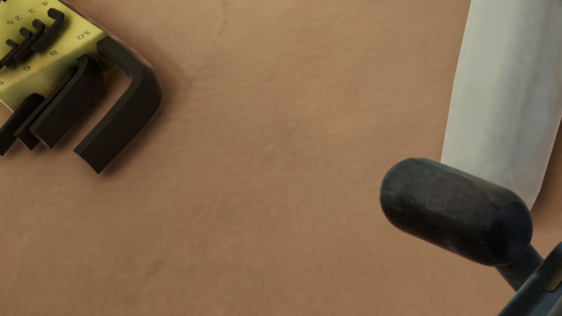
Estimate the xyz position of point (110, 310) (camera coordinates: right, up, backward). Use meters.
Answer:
(-0.065, -0.058, -0.846)

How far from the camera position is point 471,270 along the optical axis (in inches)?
29.83

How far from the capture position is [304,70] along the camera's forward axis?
874mm

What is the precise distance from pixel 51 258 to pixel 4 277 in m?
0.023

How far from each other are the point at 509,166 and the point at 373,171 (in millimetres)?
88

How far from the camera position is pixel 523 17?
757mm

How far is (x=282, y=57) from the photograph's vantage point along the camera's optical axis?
2.911 feet

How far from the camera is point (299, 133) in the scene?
2.795 feet

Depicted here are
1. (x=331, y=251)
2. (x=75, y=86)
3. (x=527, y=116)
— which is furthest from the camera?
(x=75, y=86)

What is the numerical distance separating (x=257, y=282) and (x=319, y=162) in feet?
0.179

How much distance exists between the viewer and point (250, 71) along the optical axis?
0.893 metres

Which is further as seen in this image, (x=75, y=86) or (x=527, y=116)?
(x=75, y=86)

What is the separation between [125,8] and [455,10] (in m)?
0.180

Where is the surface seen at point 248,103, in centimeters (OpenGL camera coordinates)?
(-1.3, 2.1, -88.0)

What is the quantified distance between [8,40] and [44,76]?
27 mm

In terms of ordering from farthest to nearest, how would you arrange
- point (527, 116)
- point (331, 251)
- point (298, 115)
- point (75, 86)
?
point (75, 86), point (298, 115), point (331, 251), point (527, 116)

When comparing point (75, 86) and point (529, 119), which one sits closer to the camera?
point (529, 119)

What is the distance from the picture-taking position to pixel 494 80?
750mm

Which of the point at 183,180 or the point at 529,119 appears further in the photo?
the point at 183,180

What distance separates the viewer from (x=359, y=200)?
2.658 feet

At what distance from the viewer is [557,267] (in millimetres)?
542

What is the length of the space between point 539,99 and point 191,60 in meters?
0.208

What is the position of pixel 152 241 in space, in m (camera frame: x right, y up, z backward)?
(-0.050, -0.032, -0.858)
